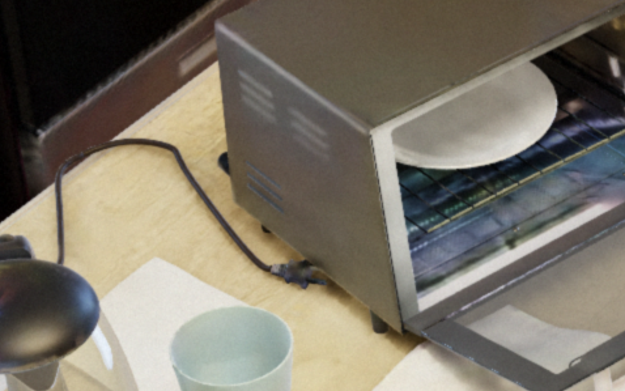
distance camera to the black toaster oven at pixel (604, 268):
197 centimetres
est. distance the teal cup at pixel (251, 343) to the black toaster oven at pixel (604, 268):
30 centimetres
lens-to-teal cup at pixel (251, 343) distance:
186 centimetres
